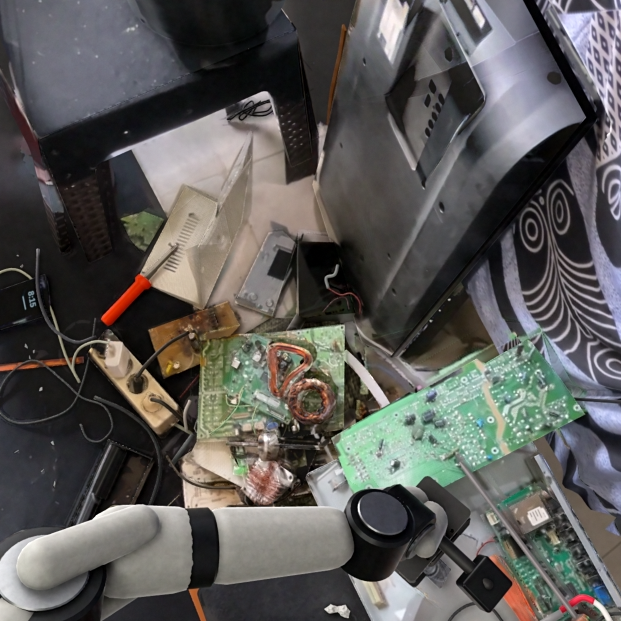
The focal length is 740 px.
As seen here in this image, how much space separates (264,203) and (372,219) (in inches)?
15.59

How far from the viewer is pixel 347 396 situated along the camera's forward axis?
4.631 ft

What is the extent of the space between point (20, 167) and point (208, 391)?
0.686 meters

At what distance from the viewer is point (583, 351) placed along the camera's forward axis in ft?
3.109

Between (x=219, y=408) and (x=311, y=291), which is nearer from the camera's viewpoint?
(x=219, y=408)

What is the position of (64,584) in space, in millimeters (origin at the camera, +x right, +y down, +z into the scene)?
(-172, 192, 521)

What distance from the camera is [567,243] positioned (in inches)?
37.06

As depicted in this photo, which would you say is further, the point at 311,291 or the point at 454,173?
the point at 311,291

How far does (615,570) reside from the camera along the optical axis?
1367 mm

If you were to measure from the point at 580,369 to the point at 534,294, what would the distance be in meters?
0.125

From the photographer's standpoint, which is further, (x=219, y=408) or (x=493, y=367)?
(x=219, y=408)

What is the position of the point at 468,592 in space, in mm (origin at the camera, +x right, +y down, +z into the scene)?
(162, 289, 762)

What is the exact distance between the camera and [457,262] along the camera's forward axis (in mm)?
1101

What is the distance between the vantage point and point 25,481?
136.3cm

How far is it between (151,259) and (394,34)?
2.376ft

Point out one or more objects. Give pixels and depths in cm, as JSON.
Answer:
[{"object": "grey rectangular plate", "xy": [267, 264], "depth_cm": 153.7}, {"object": "cream plastic casing", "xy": [195, 249], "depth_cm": 154.3}, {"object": "rotor", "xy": [268, 441], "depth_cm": 121.0}, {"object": "large green circuit board", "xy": [405, 449], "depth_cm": 94.1}, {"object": "dark grey tv", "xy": [406, 103], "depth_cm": 105.7}]

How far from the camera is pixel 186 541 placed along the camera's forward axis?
0.583m

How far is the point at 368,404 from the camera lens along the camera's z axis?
1347mm
